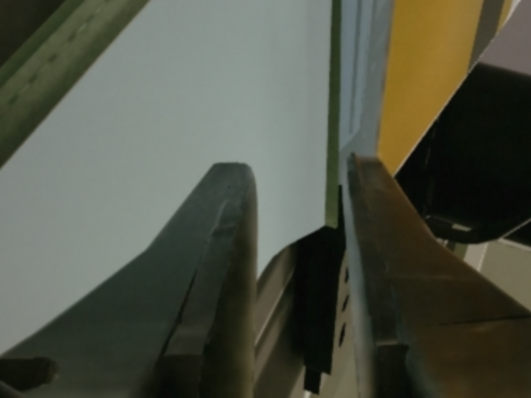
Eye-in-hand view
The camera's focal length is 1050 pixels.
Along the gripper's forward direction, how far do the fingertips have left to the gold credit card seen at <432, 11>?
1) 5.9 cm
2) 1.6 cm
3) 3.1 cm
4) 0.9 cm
3
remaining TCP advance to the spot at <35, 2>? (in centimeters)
1.1 cm
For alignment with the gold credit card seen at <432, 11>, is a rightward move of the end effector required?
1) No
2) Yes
2
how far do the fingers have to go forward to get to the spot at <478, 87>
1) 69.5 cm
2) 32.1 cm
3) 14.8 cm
3
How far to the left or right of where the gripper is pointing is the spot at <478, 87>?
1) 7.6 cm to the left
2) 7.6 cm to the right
2
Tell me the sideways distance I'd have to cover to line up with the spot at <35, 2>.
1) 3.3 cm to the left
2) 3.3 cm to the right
1
